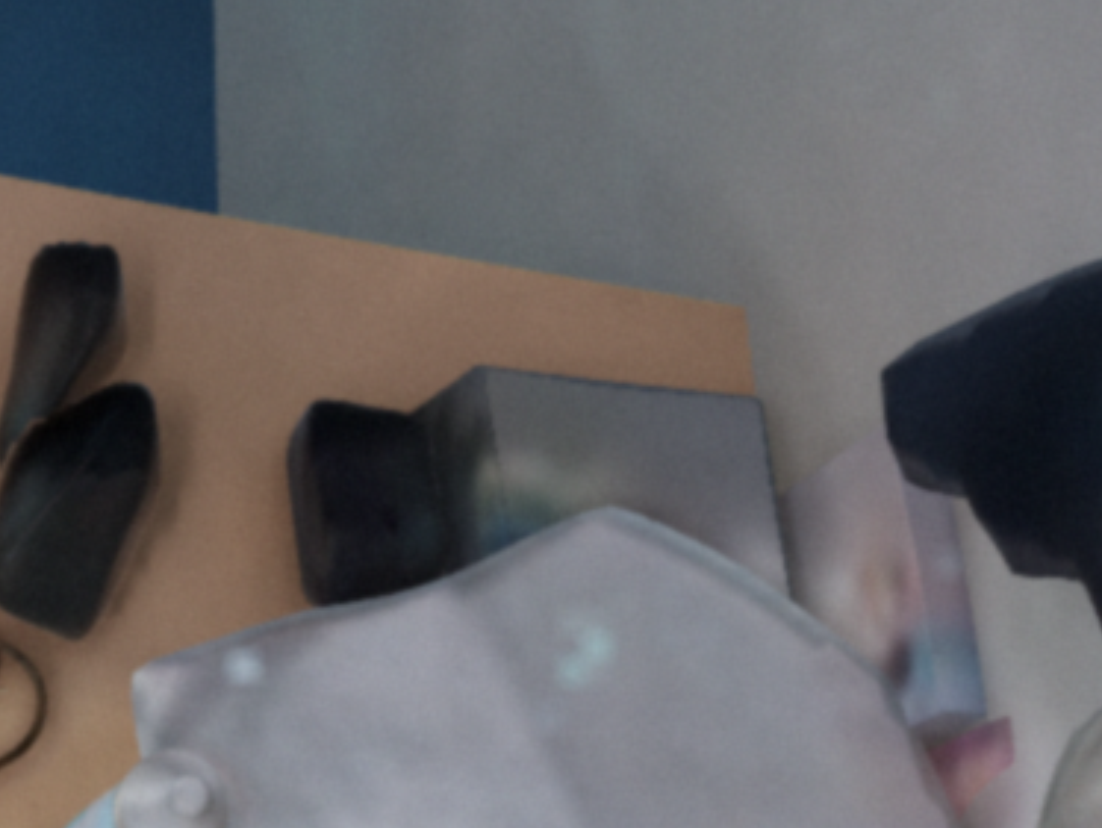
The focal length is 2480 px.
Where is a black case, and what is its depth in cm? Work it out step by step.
Pixel: (51, 511)
Endpoints: (18, 621), (124, 383)
Size in pixels = √((124 − 18)² + (621 − 383)²) = 261 px
True size ≈ 10.4 cm
Depth = focal length × true size / size in pixels = 2480 × 10.4 / 261 = 98.8 cm
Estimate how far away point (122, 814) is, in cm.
89.7
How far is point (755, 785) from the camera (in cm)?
100.9
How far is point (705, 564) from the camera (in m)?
1.051
